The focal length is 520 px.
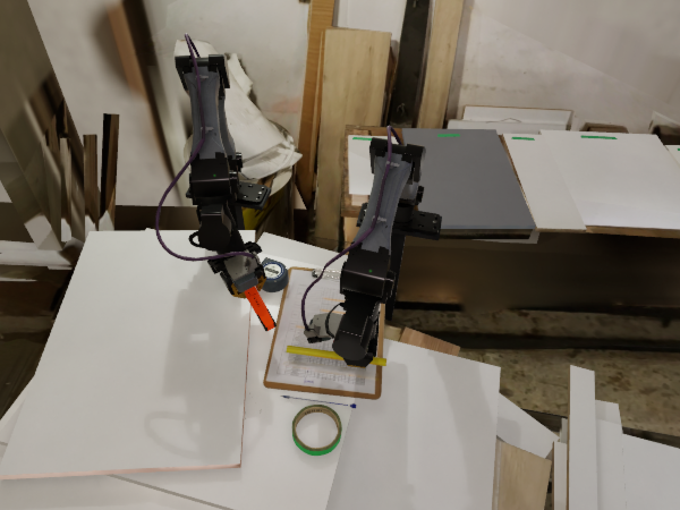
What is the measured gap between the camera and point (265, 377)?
101.5 centimetres

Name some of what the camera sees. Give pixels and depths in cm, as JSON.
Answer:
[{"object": "yellow tube", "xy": [298, 349], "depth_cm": 104.1}, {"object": "white board", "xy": [166, 406], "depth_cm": 94.8}, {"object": "orange highlighter", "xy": [261, 307], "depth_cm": 104.6}, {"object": "green tape roll", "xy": [307, 411], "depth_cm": 96.1}]

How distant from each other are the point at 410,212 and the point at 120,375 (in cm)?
73.8

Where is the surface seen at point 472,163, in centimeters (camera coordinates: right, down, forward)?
(49.6, -34.3, 196.2)

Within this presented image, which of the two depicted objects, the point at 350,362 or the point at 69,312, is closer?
the point at 350,362

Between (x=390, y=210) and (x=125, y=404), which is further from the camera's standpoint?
(x=125, y=404)

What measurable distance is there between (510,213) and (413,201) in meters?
0.708

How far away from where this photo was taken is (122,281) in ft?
3.764

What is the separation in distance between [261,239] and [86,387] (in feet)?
1.816

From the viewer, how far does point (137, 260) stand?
1.194m

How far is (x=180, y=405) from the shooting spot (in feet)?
3.120

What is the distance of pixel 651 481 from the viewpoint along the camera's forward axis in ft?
3.849

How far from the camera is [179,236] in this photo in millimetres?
1254

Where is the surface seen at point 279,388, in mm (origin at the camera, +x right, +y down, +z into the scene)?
(-116, 255, 1001)

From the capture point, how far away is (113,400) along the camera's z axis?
951 mm

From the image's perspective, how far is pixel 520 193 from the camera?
6.073 ft

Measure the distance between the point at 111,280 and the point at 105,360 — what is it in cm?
21.0

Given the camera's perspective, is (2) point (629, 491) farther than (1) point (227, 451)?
Yes
